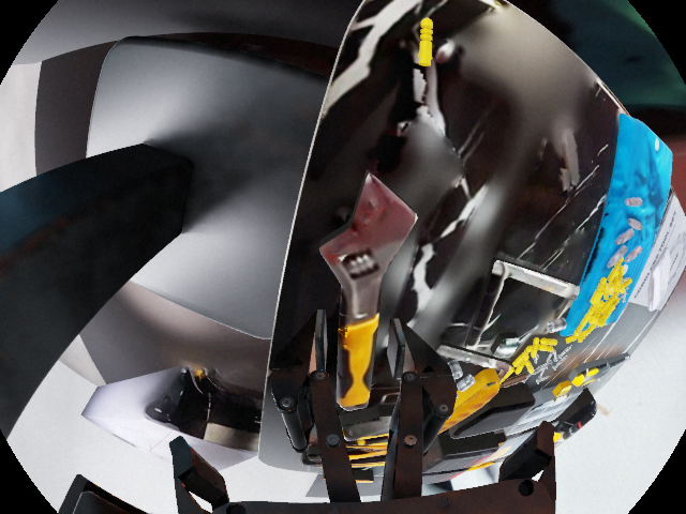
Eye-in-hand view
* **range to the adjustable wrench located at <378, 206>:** 0.104 m
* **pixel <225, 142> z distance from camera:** 0.383 m
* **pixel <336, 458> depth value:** 0.061 m
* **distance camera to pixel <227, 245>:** 0.474 m
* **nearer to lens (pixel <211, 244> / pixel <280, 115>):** pixel <280, 115>
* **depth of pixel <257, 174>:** 0.411 m
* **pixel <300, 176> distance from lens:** 0.415 m
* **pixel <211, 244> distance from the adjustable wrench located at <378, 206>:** 0.457 m
